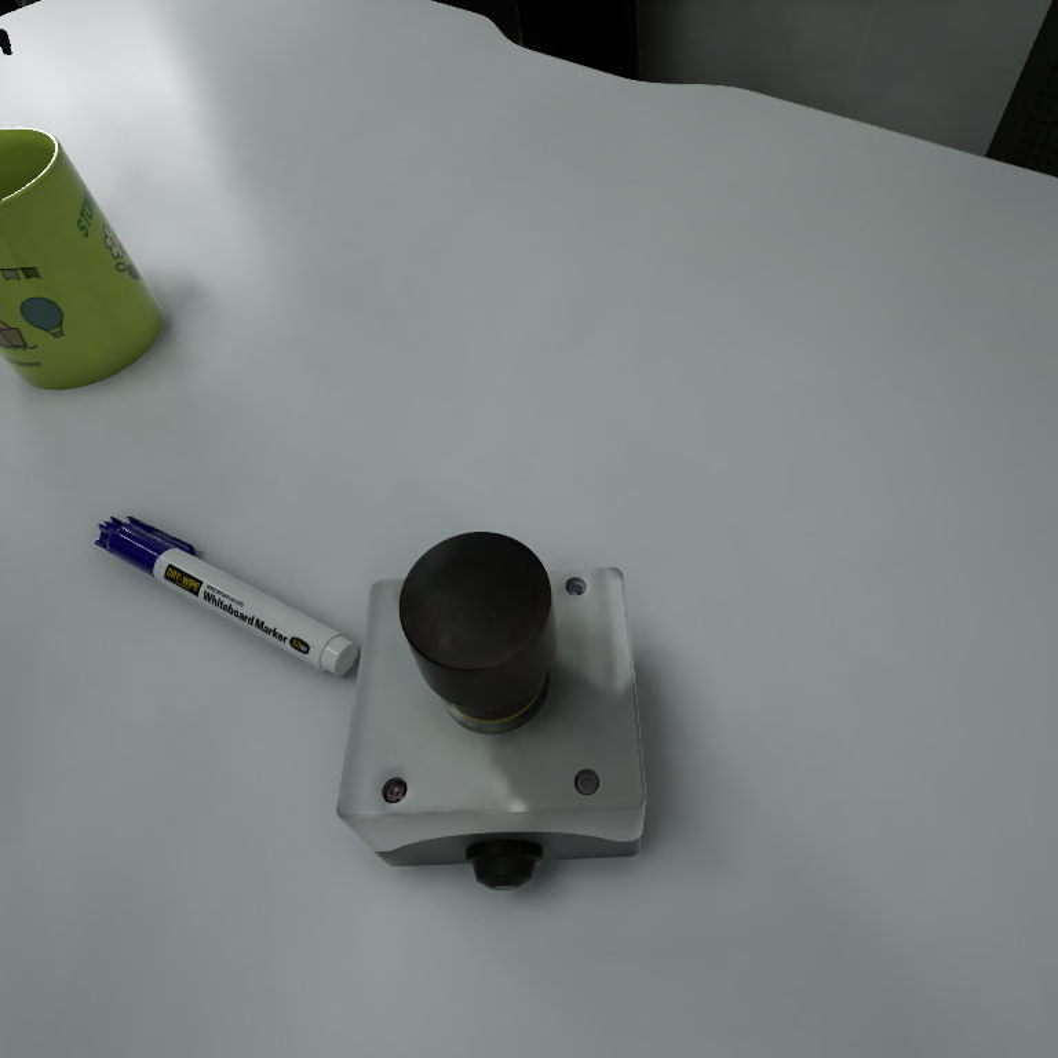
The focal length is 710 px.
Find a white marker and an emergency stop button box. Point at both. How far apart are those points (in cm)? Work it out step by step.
White marker: at (223, 591), depth: about 27.4 cm
Emergency stop button box: at (507, 784), depth: about 18.1 cm
Difference in the image plane: about 12.0 cm
Depth difference = 27.4 - 18.1 = 9.3 cm
Total distance = sqrt(difference in the image plane^2 + depth difference^2) = sqrt(12.0^2 + 9.3^2) = 15.2 cm
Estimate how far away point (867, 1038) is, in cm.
18.9
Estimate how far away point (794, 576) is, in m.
0.27
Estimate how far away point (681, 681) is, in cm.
25.1
